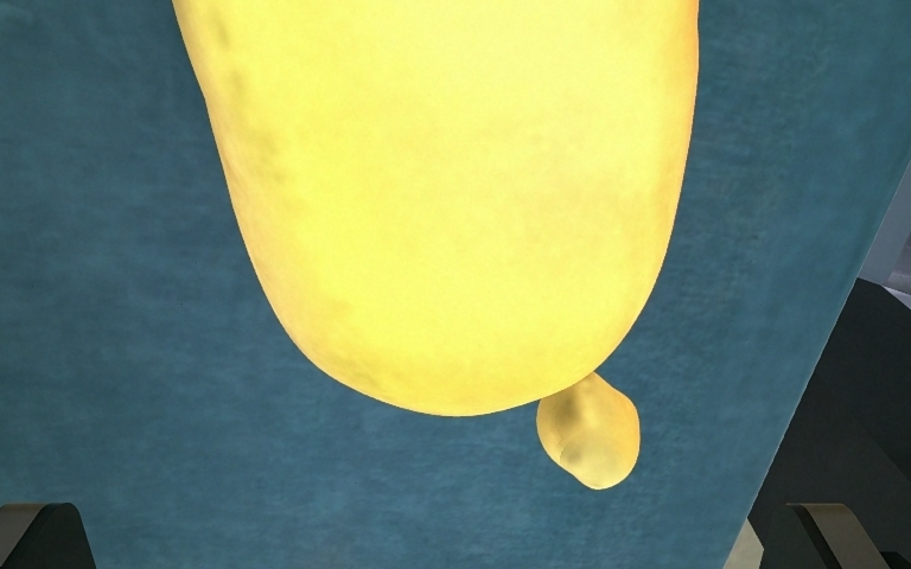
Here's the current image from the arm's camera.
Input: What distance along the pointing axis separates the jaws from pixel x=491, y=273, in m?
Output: approx. 0.05 m
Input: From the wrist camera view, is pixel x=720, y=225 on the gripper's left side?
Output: no
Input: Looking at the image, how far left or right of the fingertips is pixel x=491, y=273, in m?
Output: right: 0.01 m
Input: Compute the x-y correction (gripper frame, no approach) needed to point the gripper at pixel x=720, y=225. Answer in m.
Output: right: 0.11 m and down: 0.04 m
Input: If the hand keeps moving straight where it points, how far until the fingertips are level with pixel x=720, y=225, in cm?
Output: approx. 19 cm
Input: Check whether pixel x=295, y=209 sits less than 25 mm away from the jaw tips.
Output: no
